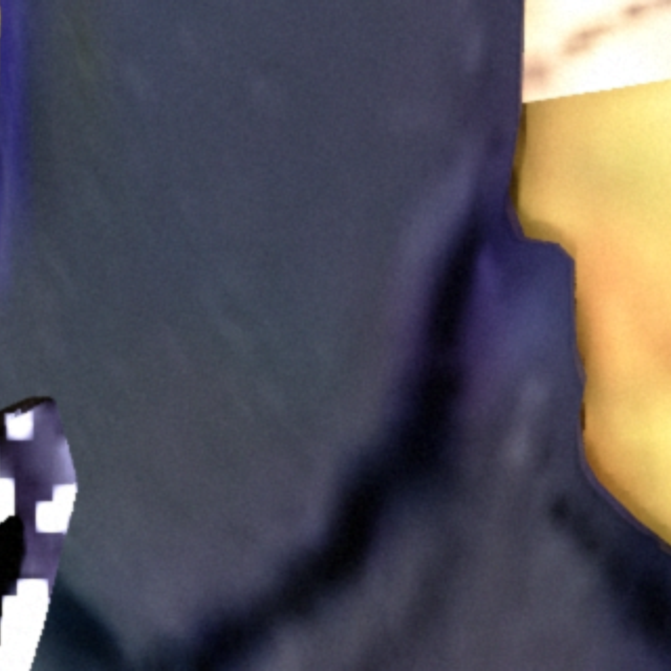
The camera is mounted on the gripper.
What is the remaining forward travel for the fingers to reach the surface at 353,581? 0.083 meters
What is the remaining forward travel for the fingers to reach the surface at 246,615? 0.091 meters
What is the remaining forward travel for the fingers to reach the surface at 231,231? 0.113 meters
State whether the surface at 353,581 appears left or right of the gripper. left
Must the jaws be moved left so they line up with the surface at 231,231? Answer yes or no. yes
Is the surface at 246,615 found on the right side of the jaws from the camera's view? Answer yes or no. no
